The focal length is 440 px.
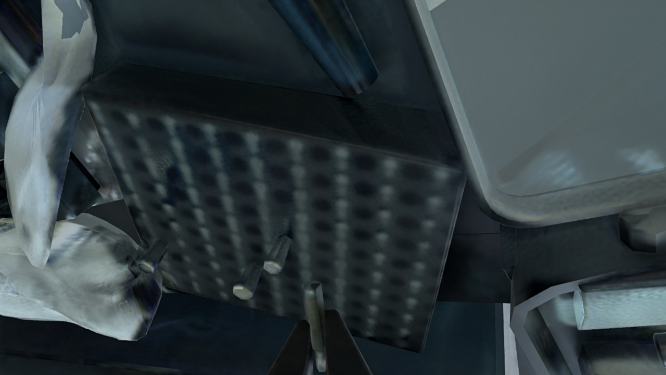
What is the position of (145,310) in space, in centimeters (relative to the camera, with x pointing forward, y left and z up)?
(14.3, 6.2, -4.0)

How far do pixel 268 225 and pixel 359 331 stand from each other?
0.05 m

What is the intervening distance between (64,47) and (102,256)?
60 millimetres

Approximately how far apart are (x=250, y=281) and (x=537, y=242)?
0.08 metres

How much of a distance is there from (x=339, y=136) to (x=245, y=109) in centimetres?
2.5

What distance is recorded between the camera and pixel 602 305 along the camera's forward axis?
0.251 feet

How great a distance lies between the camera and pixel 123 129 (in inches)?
4.53

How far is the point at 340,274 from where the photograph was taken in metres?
0.13

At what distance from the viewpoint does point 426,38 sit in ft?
0.23

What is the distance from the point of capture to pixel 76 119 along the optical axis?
0.365 ft

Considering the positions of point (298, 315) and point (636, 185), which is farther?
point (298, 315)

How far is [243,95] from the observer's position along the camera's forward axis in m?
0.11

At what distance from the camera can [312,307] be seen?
0.335ft

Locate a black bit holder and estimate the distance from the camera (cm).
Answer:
(212,166), 11.4 cm

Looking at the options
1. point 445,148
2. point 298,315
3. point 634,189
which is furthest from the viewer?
point 298,315

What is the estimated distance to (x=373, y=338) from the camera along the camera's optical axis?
0.492ft

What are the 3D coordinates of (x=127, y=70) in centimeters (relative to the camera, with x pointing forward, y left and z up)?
(11.8, 5.6, 3.2)

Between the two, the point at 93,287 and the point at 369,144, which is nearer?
the point at 369,144
